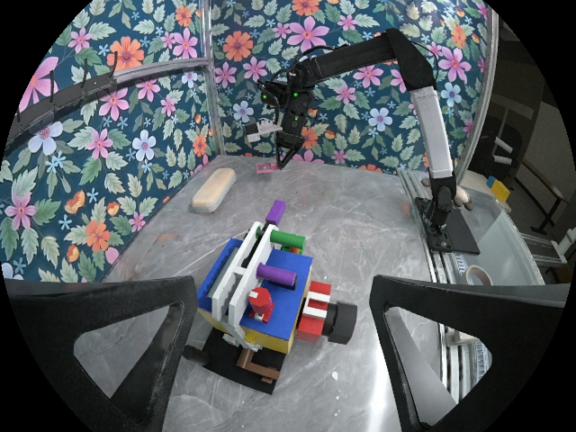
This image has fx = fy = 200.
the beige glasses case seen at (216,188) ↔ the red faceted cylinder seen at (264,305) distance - 402 mm
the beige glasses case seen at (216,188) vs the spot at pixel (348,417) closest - The spot at pixel (348,417)
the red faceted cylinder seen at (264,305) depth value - 156 mm
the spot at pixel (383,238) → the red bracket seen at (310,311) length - 302 mm
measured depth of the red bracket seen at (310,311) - 197 mm
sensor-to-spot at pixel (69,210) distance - 243 mm
